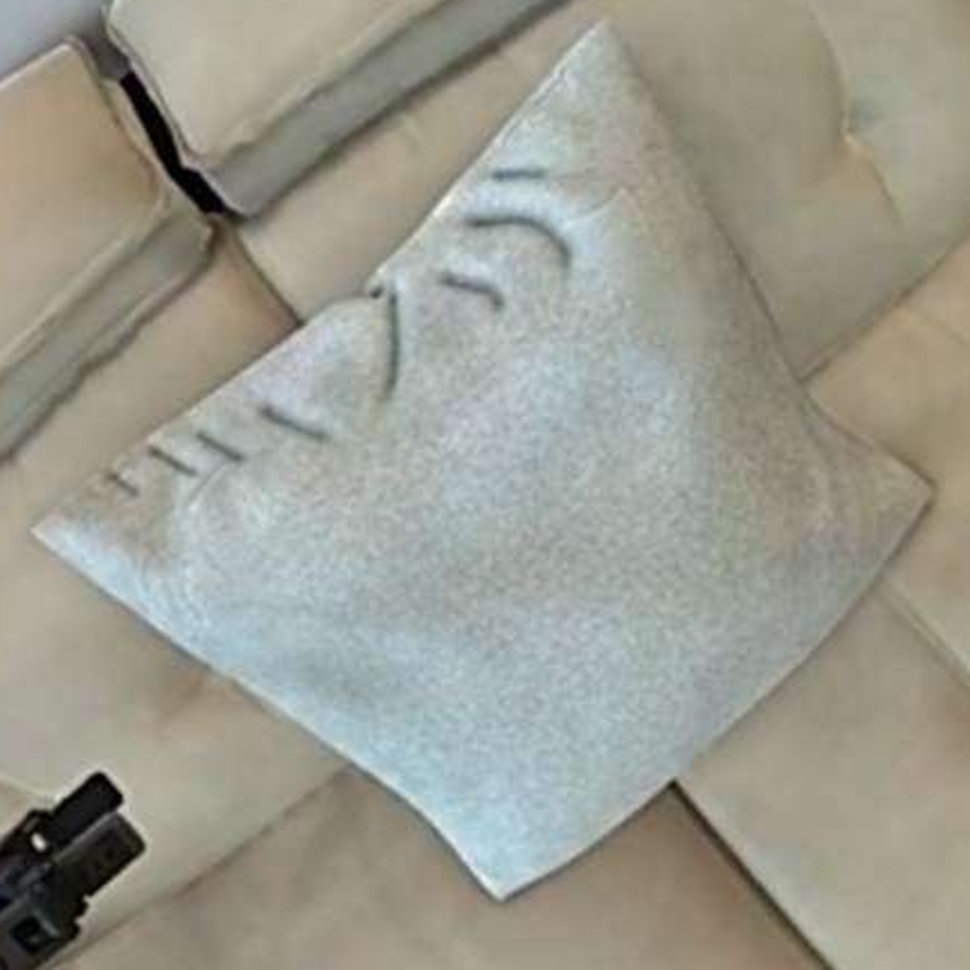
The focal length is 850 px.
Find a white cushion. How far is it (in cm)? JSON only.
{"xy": [588, 500], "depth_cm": 40.5}
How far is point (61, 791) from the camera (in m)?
0.50
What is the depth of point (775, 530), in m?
0.46
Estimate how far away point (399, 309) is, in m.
0.42
